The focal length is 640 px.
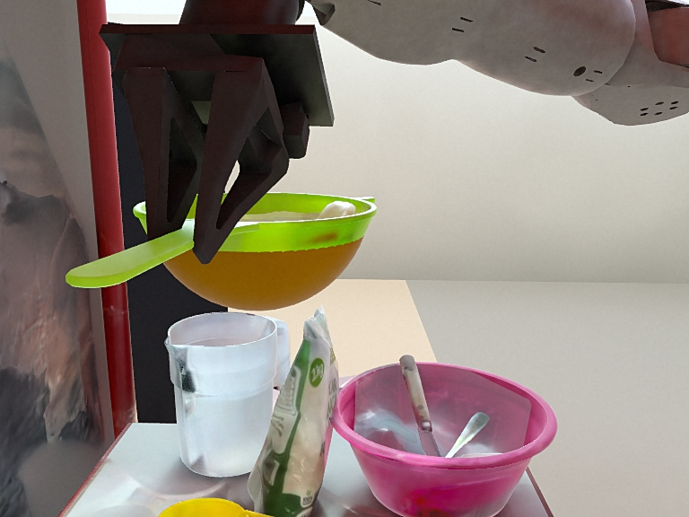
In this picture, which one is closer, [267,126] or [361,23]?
[267,126]

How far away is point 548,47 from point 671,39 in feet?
0.58

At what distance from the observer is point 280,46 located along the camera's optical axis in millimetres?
289

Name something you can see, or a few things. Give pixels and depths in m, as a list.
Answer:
- pink plastic basin (466, 495): 0.611 m
- white pitcher (211, 376): 0.684 m
- knife (426, 435): 0.705 m

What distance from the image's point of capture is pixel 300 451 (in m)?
0.63

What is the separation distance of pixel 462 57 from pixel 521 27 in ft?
0.15

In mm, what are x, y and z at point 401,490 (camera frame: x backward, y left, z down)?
(-626, -56, 228)

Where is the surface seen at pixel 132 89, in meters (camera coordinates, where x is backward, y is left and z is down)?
(-0.278, 0.092, -0.074)

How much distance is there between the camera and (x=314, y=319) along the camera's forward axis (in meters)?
0.69

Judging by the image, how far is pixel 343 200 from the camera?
1.412ft

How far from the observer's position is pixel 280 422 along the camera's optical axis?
0.62 m

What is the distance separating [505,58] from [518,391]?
1.351 feet

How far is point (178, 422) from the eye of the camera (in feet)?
2.39

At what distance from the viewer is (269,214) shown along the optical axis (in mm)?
451

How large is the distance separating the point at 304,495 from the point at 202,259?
43.1 cm

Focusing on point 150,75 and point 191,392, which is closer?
point 150,75

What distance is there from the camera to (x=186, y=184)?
306 mm
